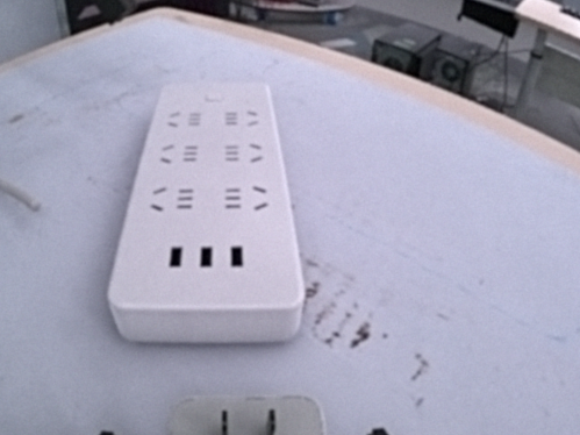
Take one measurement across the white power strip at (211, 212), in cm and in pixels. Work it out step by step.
Physical size ≈ 8.5 cm
Opposite edges: (126, 212), (291, 212)
Apparent size = 291 − 126 = 165 px
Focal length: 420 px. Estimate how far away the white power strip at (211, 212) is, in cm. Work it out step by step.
Distance = focal length × physical size / apparent size = 420 × 8.5 / 165 = 21.6 cm
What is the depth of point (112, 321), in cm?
19.9
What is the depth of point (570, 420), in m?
0.14
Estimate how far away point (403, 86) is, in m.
0.44
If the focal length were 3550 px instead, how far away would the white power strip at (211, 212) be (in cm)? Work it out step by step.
Distance = focal length × physical size / apparent size = 3550 × 8.5 / 165 = 182.9 cm
